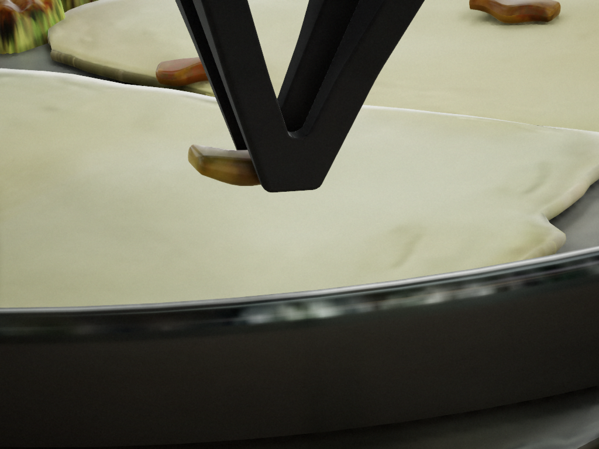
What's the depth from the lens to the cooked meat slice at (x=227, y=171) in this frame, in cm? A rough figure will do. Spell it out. fifty-one centimetres
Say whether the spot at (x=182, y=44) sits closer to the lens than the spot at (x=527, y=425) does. no
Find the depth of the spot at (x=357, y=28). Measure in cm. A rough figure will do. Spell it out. fifty centimetres
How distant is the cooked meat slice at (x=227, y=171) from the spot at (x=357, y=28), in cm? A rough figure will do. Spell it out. five centimetres
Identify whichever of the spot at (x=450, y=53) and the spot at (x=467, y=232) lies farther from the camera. the spot at (x=450, y=53)
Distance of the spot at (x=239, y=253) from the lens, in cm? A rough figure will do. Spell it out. fifty-seven centimetres
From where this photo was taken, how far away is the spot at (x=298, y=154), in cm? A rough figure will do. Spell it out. fifty-one centimetres
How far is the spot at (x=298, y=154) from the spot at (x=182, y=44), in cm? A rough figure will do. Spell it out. twenty-seven centimetres
